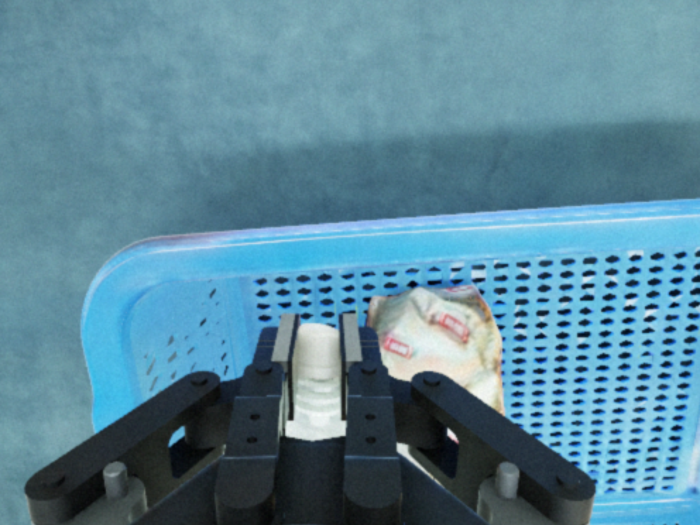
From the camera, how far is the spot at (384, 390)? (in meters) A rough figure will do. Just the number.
0.17
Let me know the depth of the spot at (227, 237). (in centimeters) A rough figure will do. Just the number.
21
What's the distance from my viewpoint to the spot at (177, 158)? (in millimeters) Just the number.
307
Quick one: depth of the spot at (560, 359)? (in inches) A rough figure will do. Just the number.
14
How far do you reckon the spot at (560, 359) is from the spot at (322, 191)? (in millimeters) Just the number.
173
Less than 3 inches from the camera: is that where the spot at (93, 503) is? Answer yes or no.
no
